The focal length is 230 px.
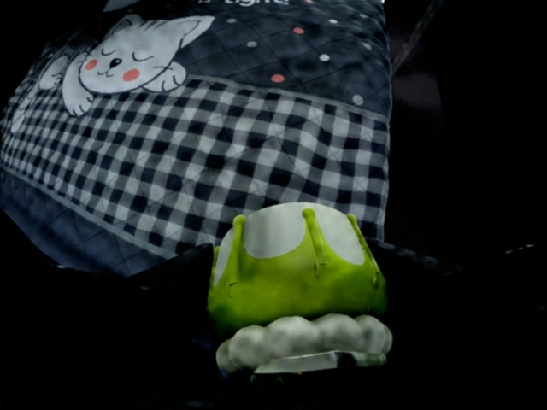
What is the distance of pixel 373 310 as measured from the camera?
0.199 ft

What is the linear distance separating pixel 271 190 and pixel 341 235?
0.07 meters

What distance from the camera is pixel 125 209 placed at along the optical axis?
0.427 ft

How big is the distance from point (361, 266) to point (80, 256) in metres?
0.17

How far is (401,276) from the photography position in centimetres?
7.7

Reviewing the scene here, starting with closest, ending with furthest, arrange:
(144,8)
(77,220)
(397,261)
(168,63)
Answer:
(397,261) → (77,220) → (168,63) → (144,8)

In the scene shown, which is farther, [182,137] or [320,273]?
[182,137]

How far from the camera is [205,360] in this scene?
1.848 ft

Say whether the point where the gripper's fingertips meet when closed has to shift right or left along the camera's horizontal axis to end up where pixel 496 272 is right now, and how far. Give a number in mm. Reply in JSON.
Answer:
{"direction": "right", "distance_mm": 48}

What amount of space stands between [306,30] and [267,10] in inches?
2.01

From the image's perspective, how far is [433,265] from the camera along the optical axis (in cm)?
6.6

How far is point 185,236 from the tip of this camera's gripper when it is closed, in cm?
6.2

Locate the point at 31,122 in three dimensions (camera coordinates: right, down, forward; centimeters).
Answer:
(-27.0, -9.2, 14.5)

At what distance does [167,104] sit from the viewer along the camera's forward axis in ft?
0.49

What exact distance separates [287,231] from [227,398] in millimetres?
762

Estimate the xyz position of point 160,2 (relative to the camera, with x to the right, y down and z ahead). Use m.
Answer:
(-0.142, -0.253, 0.188)

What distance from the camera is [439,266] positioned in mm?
64

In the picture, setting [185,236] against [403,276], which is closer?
[403,276]

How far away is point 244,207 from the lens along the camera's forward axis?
0.13 meters

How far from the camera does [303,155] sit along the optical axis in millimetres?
141

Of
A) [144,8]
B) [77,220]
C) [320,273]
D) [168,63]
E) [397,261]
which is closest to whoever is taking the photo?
[320,273]

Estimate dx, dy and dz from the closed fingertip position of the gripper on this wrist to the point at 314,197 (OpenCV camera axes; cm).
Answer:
(1.6, -2.7, 2.5)

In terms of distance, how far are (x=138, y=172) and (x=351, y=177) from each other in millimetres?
138

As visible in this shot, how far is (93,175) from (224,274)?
0.466 feet

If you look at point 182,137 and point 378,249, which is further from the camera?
point 182,137

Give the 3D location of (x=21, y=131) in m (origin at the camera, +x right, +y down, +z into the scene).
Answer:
(-0.287, -0.083, 0.143)

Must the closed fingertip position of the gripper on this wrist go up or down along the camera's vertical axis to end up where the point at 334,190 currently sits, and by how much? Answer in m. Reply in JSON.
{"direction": "up", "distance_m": 0.032}
